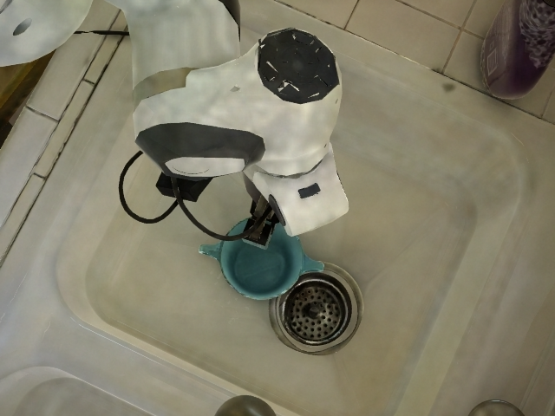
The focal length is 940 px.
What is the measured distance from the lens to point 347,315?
1.171m

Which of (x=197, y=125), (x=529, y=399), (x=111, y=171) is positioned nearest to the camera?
(x=197, y=125)

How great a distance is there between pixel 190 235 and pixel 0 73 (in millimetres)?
322

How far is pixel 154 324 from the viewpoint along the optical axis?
3.721ft

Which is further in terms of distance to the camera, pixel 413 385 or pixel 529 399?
pixel 413 385

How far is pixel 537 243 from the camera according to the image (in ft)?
3.140

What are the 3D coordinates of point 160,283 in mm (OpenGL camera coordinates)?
(-142, -92, -1146)

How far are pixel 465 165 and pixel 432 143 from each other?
51mm

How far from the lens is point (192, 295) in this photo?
1.146m

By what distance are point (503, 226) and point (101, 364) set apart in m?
0.442

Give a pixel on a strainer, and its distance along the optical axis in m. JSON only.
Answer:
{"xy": [303, 308], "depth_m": 1.196}

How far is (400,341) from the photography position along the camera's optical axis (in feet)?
3.718

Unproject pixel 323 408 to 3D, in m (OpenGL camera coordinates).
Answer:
(0.054, -0.237, -1.116)

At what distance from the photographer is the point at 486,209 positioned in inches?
43.33

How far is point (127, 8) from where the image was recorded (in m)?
0.802

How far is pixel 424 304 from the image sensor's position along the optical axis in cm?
113.9

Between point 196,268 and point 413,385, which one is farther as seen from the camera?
point 196,268

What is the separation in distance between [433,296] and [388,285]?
0.181 feet
